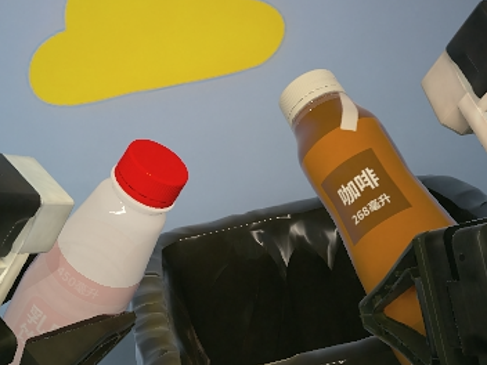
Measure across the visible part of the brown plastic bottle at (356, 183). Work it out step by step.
True size: about 4.6 cm
Opposite edges: (325, 207), (399, 152)
Size in pixels = sqrt((399 - 325)^2 + (207 - 152)^2) = 92 px
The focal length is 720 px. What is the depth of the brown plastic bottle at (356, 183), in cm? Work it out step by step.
Distance from the camera = focal length * true size / size in pixels = 720 * 4.6 / 92 = 36.0 cm
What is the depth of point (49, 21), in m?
0.688
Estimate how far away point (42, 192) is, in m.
0.266
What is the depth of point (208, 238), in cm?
66.4
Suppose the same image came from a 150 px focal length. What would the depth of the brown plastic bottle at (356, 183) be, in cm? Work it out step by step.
Distance from the camera = focal length * true size / size in pixels = 150 * 4.6 / 92 = 7.5 cm
